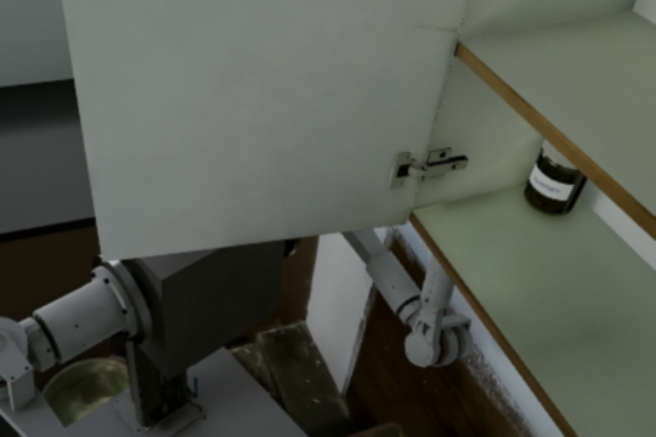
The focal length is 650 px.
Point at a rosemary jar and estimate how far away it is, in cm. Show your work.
Position in the image: (542, 185)
Edges: (530, 174), (578, 198)
Span in pixels = √((578 − 530)² + (198 − 174)²) = 54 px
Physical span ≈ 7.8 cm
Depth = focal length × physical span / span in pixels = 650 × 7.8 / 54 = 93.9 cm
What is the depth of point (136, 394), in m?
1.647
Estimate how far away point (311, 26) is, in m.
0.734
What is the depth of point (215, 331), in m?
1.211
